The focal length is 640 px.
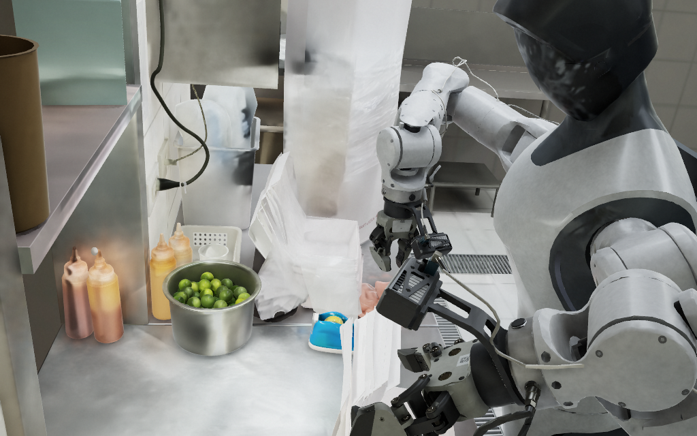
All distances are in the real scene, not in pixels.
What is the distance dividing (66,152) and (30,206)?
0.673 feet

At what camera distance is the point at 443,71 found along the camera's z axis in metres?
1.368

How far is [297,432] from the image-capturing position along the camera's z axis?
1046 mm

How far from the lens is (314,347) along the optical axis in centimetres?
123.8

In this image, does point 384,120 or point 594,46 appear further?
point 384,120

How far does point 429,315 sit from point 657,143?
0.636 metres

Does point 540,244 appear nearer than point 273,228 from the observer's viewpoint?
Yes

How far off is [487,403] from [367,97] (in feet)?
3.116

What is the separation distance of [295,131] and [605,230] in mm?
773

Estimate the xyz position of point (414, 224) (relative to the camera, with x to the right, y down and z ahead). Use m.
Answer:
(0.124, 0.012, 1.218)

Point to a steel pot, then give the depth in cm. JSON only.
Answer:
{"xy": [212, 340], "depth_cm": 117.7}

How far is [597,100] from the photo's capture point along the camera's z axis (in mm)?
900

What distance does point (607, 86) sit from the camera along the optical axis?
88.8 cm

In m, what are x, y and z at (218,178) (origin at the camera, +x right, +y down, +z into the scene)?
(-0.321, -0.096, 1.584)

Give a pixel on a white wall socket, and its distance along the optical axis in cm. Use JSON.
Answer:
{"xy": [157, 178], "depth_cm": 133.7}

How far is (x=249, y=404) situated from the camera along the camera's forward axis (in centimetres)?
109.5

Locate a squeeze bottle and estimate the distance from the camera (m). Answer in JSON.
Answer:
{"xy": [103, 329], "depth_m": 1.187}

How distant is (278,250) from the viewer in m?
1.262

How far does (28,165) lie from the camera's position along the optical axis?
1.862 feet

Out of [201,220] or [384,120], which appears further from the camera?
[201,220]
